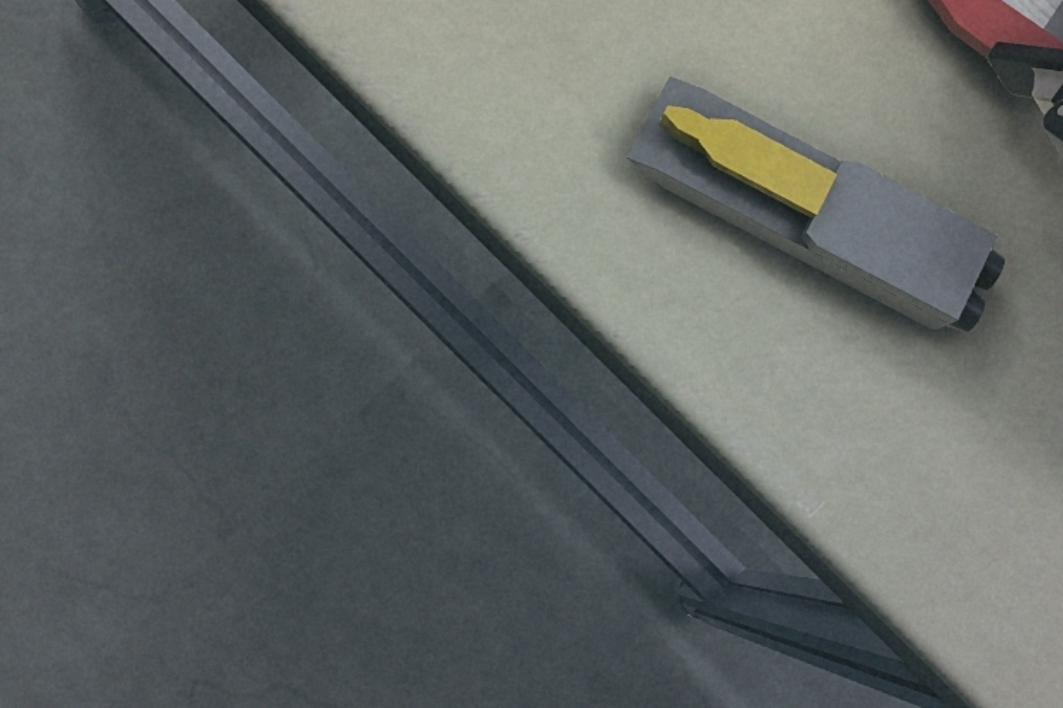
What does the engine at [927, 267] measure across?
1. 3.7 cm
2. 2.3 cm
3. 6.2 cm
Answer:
1.
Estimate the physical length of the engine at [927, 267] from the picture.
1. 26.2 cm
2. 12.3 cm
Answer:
2.
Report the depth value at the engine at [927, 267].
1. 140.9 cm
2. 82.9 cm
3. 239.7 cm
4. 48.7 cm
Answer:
4.
